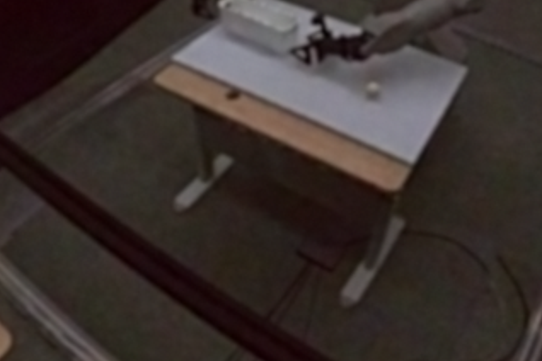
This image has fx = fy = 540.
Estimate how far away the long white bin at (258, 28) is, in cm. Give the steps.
Real span ≈ 27.2 cm
Edge pixels: (219, 8), (296, 38)
Span in the image = √((296 - 219)² + (38 - 8)²) = 83 px
Distance = focal length · real span / span in the image = 540 · 27.2 / 83 = 177.0 cm
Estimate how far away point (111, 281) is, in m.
1.78
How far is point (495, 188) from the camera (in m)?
2.00
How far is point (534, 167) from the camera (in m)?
2.07
